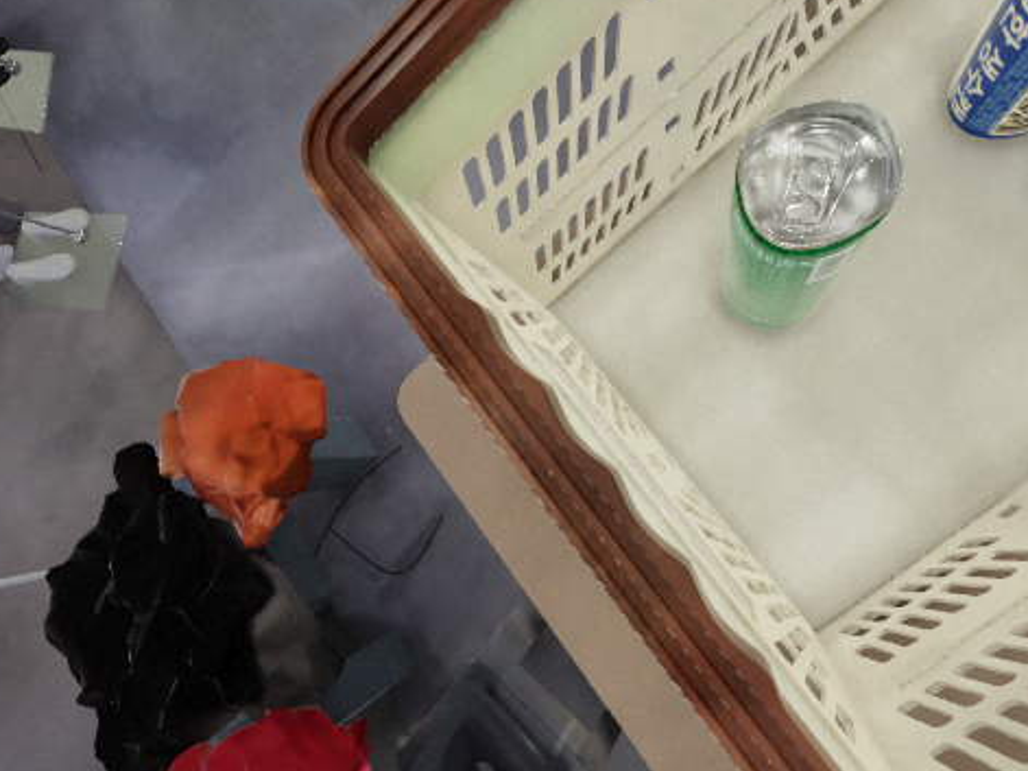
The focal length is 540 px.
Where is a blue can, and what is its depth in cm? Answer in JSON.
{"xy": [1005, 92], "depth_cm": 24.7}
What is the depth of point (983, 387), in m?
0.274
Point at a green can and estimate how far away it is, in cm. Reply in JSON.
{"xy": [782, 252], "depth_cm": 18.4}
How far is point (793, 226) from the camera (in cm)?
18.1
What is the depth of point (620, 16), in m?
0.180
